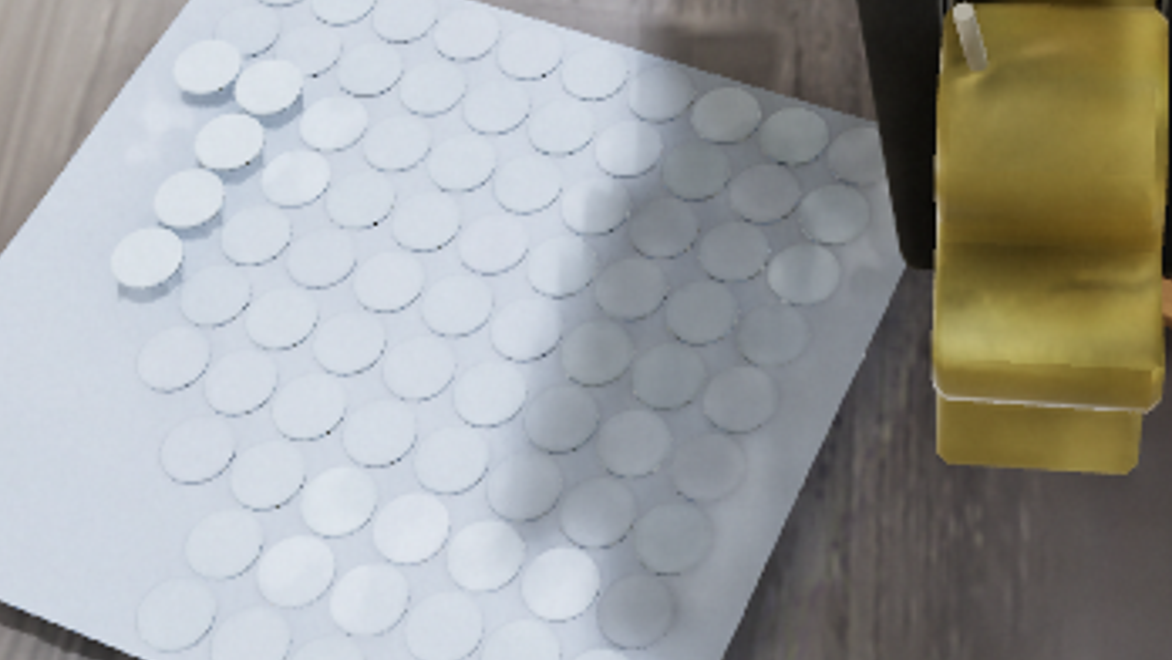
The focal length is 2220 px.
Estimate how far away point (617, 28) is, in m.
0.348
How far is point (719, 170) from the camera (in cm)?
32.7
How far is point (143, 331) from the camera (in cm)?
31.5
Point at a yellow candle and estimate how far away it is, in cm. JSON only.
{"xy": [1015, 267], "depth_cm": 18.3}
